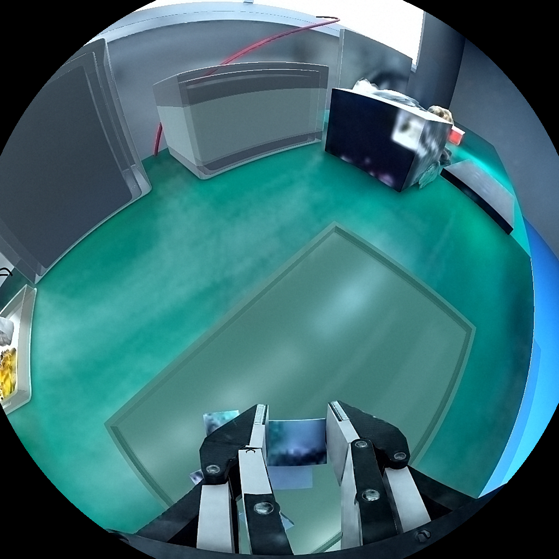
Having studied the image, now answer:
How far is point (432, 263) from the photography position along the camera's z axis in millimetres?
213

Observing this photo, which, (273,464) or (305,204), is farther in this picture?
(305,204)

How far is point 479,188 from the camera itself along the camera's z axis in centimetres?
31.7

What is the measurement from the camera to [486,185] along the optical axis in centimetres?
34.1

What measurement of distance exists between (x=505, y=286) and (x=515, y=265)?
0.102 metres

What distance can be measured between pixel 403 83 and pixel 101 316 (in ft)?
4.394

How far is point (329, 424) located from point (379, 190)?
0.329 metres

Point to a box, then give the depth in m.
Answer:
(402, 143), 0.232 m

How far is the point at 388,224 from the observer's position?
247 mm

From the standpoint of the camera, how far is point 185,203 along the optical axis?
271mm

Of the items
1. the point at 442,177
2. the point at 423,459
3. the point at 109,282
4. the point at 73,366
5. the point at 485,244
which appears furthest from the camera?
the point at 442,177

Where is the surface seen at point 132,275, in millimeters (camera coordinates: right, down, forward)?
(-171, -5, 204)

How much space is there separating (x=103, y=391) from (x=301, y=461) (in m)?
0.188

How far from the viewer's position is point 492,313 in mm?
172

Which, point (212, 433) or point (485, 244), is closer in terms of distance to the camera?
point (212, 433)

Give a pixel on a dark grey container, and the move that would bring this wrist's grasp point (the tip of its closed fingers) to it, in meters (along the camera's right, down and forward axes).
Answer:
[86, 169], offset (-0.292, -0.238, 0.092)

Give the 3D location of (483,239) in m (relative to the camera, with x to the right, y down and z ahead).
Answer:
(0.364, -0.071, 0.245)

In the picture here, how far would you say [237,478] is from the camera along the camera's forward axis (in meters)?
0.053

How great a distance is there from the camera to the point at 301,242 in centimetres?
22.6
